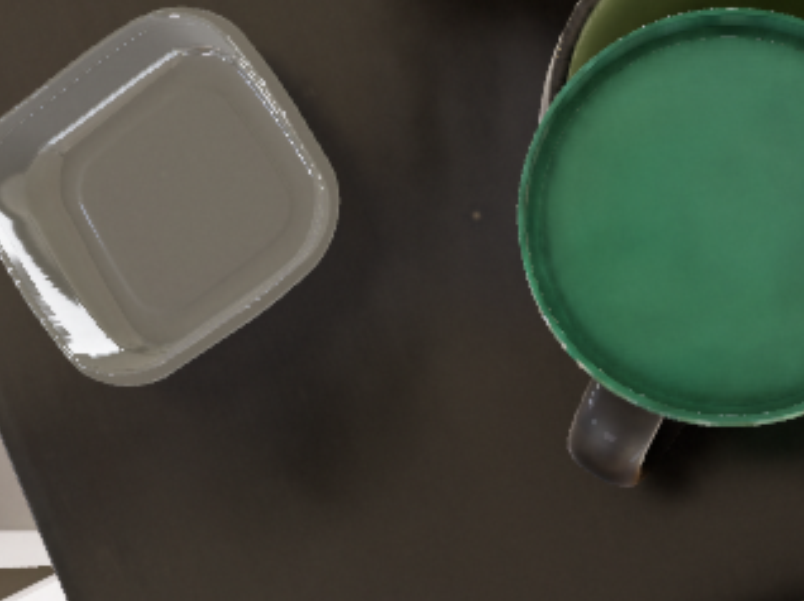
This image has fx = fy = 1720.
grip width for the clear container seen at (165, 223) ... 91 mm.
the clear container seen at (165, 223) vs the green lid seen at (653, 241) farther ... The clear container.
